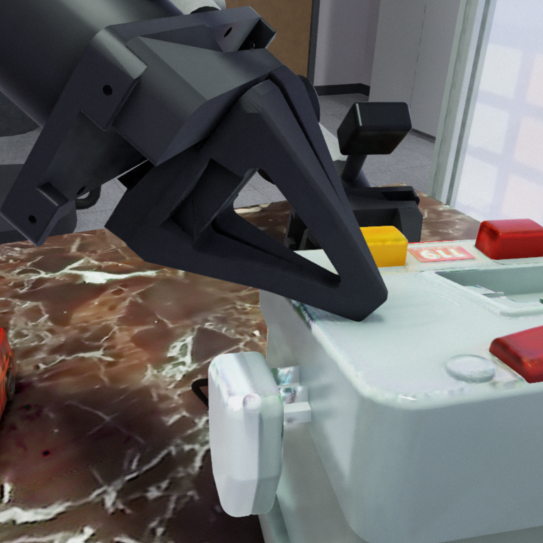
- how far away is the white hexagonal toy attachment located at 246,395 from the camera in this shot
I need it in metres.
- 0.179 metres
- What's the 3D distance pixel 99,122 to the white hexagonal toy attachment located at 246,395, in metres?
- 0.090 metres
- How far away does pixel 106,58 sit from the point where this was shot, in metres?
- 0.131 metres
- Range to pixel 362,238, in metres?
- 0.189 metres
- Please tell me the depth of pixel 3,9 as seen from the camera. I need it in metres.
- 0.160 metres
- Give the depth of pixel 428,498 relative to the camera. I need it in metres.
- 0.168 metres
